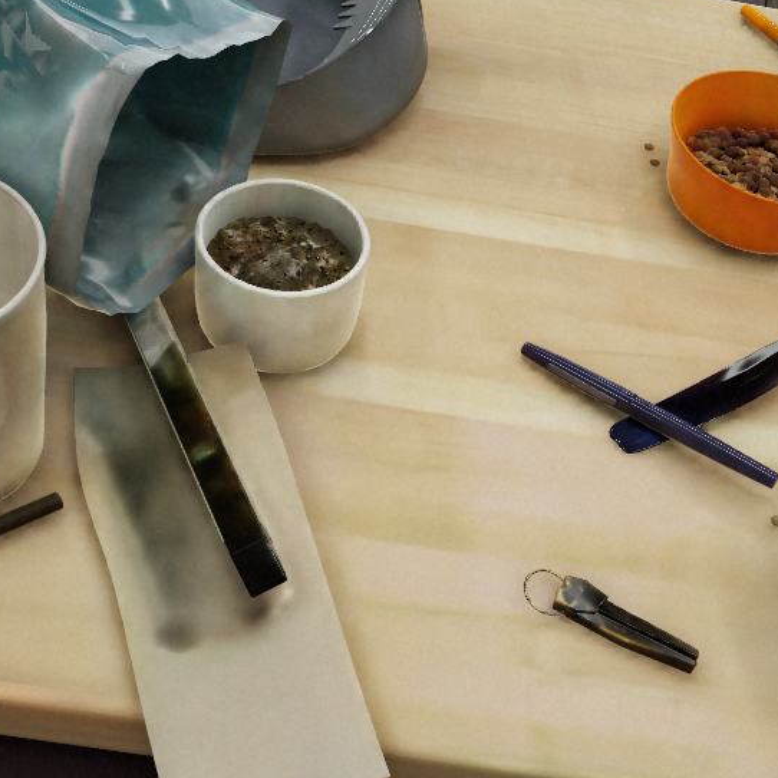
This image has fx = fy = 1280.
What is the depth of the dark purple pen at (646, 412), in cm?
62.2
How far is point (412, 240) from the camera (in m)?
0.682
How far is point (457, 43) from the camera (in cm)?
80.1
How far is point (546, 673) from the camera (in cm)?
52.9
